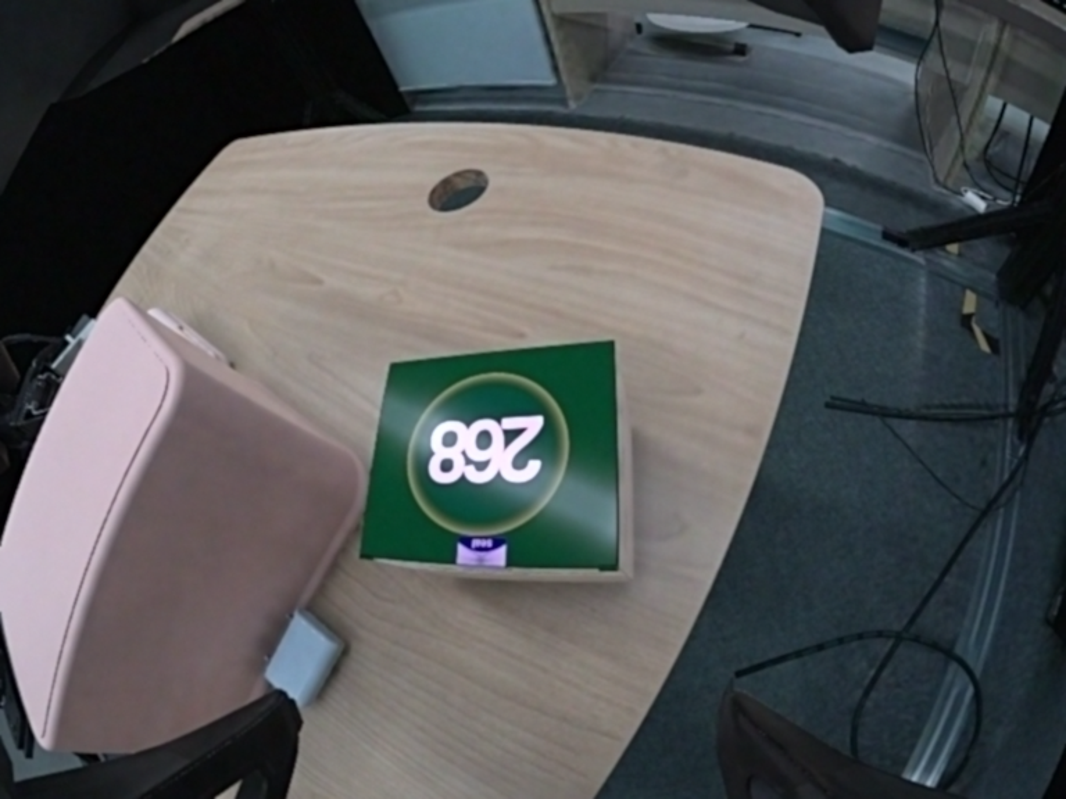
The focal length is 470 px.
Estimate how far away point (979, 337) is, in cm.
70.4
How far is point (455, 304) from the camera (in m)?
0.276
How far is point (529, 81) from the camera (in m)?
1.252
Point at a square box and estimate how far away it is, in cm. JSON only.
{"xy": [465, 430], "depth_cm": 15.1}
